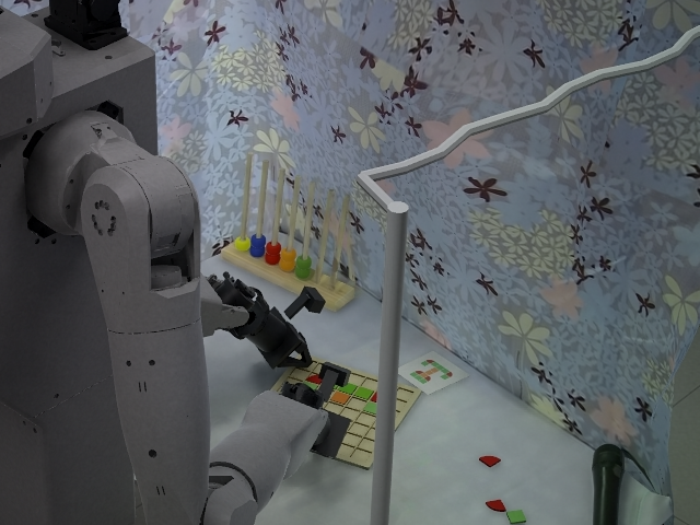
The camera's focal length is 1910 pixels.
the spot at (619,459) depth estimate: 3.0 m.
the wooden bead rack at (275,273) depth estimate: 3.4 m.
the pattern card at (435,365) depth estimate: 3.2 m.
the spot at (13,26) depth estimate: 2.2 m.
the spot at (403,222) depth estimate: 2.0 m.
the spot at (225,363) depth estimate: 3.2 m.
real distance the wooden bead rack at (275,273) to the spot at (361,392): 0.3 m.
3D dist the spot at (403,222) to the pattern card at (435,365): 1.3 m.
